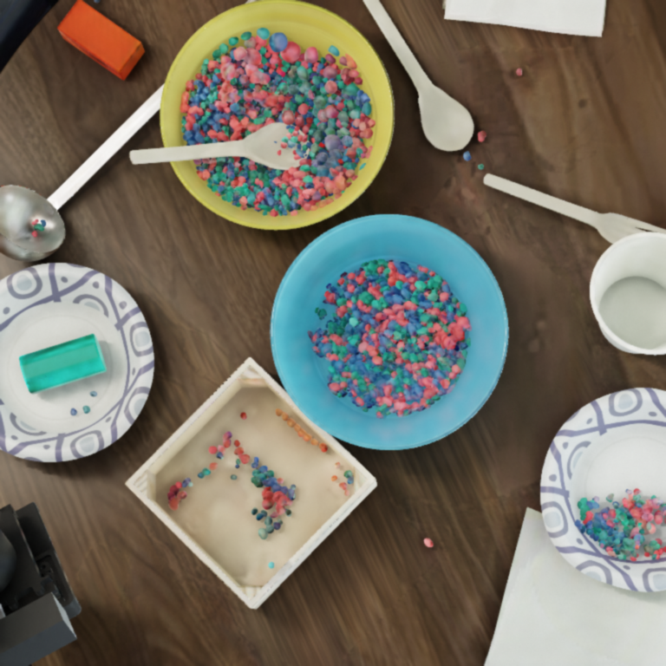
3D dist the blue bowl near column 401, row 242 to the wooden box near column 234, row 529	0.8 ft
estimated depth of the blue bowl near column 401, row 242	5.7 ft
depth reading for the spot at pixel column 581, row 30	5.9 ft
camera range to the spot at pixel column 422, row 163	5.9 ft
the spot at pixel column 83, row 409 depth from viewpoint	5.8 ft
the yellow bowl near column 313, row 20 distance from lens	5.8 ft
